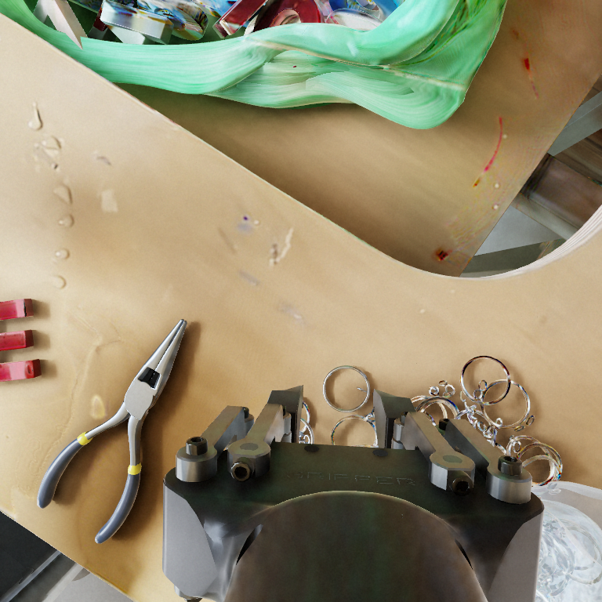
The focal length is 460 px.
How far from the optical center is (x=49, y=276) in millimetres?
250

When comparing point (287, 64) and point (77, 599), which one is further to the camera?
point (77, 599)

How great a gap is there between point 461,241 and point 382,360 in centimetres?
10.7

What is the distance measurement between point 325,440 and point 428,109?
188 millimetres

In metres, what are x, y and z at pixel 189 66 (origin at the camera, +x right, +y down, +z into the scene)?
(-0.064, -0.135, 0.264)

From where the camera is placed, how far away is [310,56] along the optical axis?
24.1 centimetres

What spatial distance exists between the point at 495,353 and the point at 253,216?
14.4cm

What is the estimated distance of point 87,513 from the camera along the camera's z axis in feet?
0.83

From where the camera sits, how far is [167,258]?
245mm

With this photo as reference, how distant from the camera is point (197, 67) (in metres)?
0.26

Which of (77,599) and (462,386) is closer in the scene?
(462,386)

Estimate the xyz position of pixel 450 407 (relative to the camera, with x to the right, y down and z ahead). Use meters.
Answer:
(0.076, 0.054, 0.235)

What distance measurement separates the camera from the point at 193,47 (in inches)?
10.31

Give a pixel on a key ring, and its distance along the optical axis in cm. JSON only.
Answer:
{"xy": [479, 402], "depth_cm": 23.0}

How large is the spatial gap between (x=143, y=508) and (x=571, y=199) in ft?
1.04

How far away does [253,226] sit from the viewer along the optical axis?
0.793 feet

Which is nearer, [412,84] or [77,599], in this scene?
[412,84]

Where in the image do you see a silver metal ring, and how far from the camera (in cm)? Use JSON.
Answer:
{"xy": [358, 407], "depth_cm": 23.9}

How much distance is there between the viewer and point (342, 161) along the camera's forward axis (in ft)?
0.98
